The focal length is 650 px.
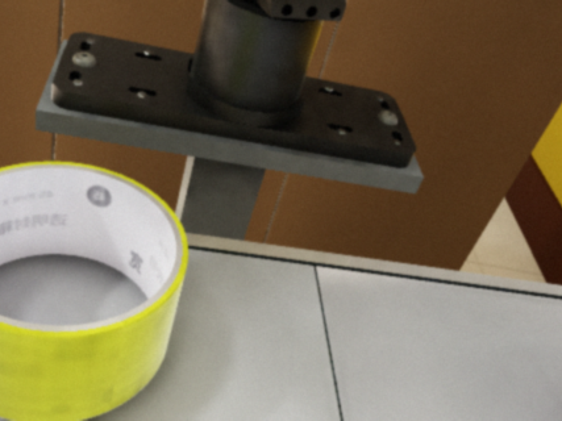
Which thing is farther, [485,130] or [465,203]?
[465,203]

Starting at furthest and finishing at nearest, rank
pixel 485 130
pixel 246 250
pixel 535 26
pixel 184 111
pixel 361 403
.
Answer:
pixel 485 130
pixel 535 26
pixel 184 111
pixel 246 250
pixel 361 403

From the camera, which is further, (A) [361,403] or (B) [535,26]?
(B) [535,26]

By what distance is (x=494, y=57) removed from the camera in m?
1.020

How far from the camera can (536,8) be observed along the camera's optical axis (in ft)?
3.193

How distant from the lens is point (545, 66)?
1.034 metres

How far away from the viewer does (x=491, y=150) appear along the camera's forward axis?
1.131 metres

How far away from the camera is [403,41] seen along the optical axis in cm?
99.8

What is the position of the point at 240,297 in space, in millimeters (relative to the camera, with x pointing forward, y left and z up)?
(281, 18, -38)

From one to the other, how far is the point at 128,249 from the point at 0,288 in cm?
5.1

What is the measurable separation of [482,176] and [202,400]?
1.015 metres

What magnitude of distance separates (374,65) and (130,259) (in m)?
0.820

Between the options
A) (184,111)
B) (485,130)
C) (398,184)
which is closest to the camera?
(184,111)

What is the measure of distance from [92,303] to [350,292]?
0.116m

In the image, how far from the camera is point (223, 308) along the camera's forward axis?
27.3 centimetres

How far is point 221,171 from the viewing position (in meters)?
0.378

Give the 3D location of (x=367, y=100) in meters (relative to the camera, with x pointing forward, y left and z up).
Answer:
(0.402, -0.053, 0.067)

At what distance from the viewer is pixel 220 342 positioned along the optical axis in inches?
10.20

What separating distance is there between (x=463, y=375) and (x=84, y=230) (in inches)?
6.72

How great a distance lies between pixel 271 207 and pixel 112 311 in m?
0.939

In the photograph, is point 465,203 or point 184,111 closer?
point 184,111

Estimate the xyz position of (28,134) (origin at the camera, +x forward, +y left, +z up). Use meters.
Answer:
(1.077, 0.421, 0.126)

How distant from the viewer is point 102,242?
0.268 meters
